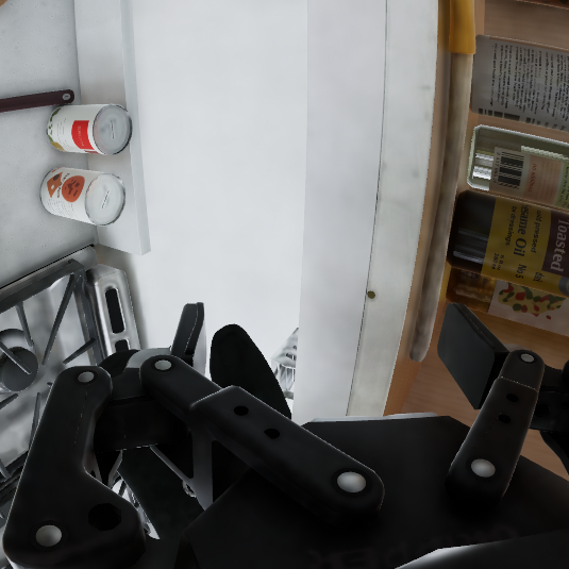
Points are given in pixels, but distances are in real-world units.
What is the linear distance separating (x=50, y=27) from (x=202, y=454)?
25.93 inches

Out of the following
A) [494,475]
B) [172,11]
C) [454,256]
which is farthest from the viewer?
[172,11]

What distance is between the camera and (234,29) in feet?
1.566

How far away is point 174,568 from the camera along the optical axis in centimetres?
6.4

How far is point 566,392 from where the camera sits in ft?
0.370

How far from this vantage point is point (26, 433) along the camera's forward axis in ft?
2.273

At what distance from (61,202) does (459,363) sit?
575 mm

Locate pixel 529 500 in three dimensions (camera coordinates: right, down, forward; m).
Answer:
(0.048, 0.041, 0.073)

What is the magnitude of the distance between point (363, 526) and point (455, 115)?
0.157 m

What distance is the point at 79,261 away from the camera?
0.677 metres

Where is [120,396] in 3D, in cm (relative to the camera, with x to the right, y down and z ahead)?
(-4.0, 2.8, 10.4)

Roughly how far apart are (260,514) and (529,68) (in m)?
0.279

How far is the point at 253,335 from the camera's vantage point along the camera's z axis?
26.31 inches

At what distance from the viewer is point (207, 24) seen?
489mm

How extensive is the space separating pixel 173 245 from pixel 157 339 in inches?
8.11

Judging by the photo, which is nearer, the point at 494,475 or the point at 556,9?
the point at 494,475

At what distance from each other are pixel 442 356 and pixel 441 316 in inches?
11.03

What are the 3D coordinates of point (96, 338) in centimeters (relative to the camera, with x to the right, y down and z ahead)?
(-31.2, 9.2, 71.0)

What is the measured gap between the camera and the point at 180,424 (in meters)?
0.112

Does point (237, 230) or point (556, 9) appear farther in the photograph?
point (237, 230)

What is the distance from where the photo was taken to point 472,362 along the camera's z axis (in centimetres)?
13.9

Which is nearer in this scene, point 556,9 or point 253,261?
point 556,9

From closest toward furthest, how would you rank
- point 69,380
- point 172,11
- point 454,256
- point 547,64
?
point 69,380
point 547,64
point 454,256
point 172,11
